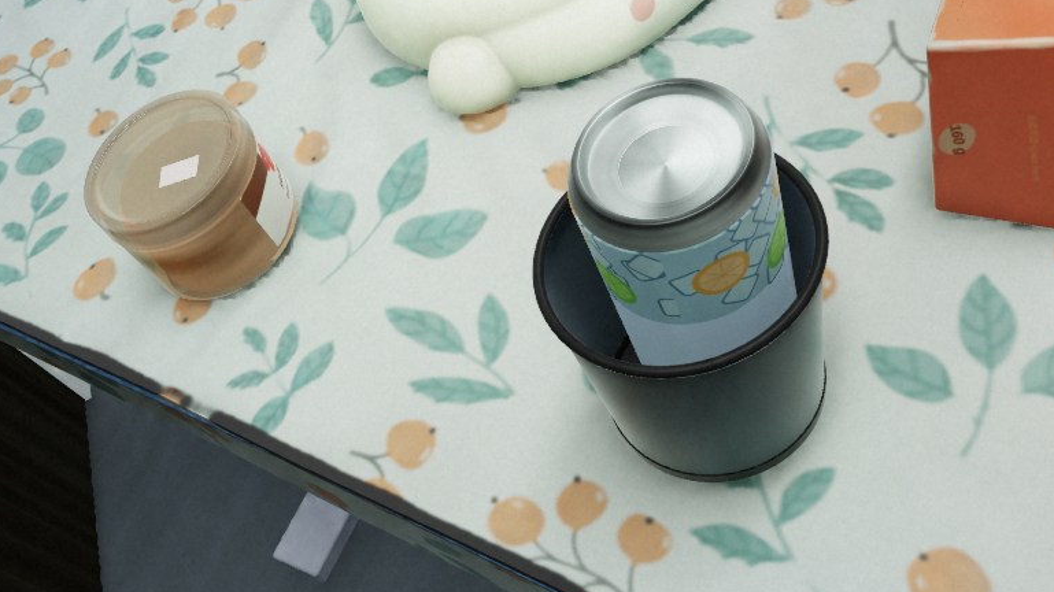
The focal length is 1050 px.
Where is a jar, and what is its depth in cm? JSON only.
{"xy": [266, 222], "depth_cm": 50.1}
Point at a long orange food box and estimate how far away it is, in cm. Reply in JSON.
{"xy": [1047, 89], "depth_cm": 34.4}
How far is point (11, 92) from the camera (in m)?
0.686
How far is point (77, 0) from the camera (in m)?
0.714
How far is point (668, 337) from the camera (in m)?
0.324
